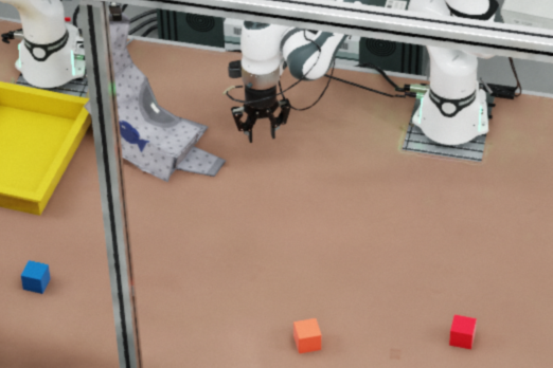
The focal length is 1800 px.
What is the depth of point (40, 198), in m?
4.305
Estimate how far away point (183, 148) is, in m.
4.393
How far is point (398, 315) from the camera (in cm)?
405.4
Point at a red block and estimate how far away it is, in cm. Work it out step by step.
Pixel: (465, 335)
Endpoints: (459, 346), (465, 316)
Span in pixels = √((465 − 459)² + (346 − 316)²) = 31 px
Actual span ≈ 6.8 cm
Distance from the camera = focal length × actual span / span in pixels = 1800 × 6.8 / 31 = 394.8 cm
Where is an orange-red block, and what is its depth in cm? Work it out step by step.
Pixel: (306, 339)
Endpoints: (304, 320), (310, 351)
Span in pixels = √((310 − 304)² + (351 − 320)²) = 32 px
Actual span ≈ 7.1 cm
Distance from the camera = focal length × actual span / span in pixels = 1800 × 7.1 / 32 = 399.4 cm
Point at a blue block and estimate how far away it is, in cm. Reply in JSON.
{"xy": [40, 274], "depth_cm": 414.7}
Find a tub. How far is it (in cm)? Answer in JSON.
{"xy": [10, 125], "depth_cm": 460.0}
